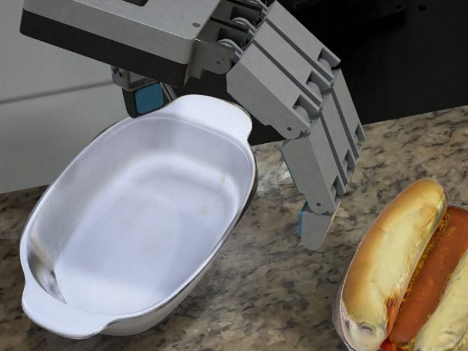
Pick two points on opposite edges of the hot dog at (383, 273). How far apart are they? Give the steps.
Physical size: about 14.0 cm
Edges: (343, 340), (439, 182)
Size in the image = sqrt((439 - 343)^2 + (340 - 182)^2) = 185 px
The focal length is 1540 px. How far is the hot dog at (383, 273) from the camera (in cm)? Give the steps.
Distance from the camera = focal length * physical size / size in the image = 1540 * 14.0 / 185 = 116.5 cm
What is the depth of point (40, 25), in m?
0.979
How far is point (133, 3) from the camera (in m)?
0.996
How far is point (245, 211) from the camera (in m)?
1.149
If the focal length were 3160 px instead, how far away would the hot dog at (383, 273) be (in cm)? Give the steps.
Distance from the camera = focal length * physical size / size in the image = 3160 * 14.0 / 185 = 239.1 cm
